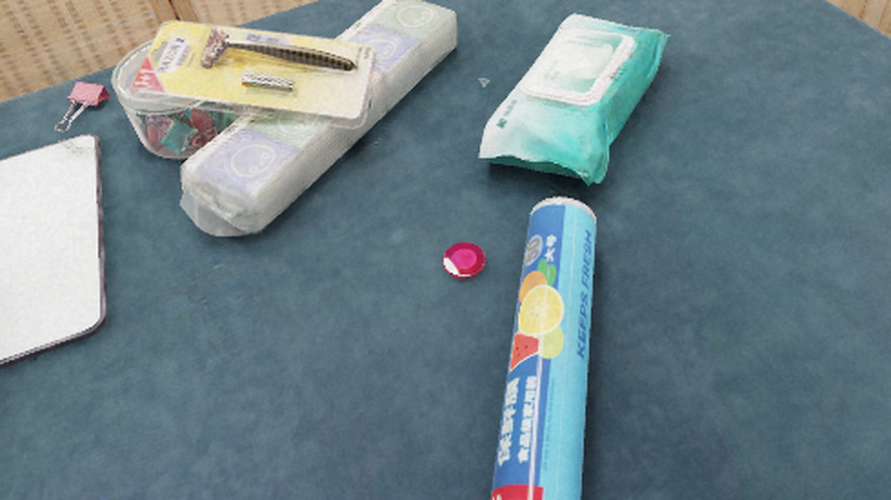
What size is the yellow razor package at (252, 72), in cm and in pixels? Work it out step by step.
True size ≈ 18.5 cm
Opposite edges: (143, 58), (368, 87)
Size in pixels = √((368 − 143)² + (87 − 58)²) = 227 px
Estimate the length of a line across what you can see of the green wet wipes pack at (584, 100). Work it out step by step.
True size ≈ 8.9 cm
Opposite edges: (527, 72), (625, 121)
Size in pixels = √((625 − 527)² + (121 − 72)²) = 110 px
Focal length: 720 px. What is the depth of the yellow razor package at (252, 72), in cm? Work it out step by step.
Depth = focal length × true size / size in pixels = 720 × 18.5 / 227 = 58.7 cm
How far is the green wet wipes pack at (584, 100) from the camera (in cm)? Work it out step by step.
Depth = focal length × true size / size in pixels = 720 × 8.9 / 110 = 58.3 cm
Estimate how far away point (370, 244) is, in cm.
53.7
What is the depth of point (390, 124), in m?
0.633
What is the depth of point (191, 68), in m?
0.590
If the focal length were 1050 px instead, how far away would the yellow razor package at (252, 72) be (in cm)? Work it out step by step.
Depth = focal length × true size / size in pixels = 1050 × 18.5 / 227 = 85.6 cm
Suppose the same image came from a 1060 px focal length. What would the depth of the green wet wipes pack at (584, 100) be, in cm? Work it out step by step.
Depth = focal length × true size / size in pixels = 1060 × 8.9 / 110 = 85.8 cm
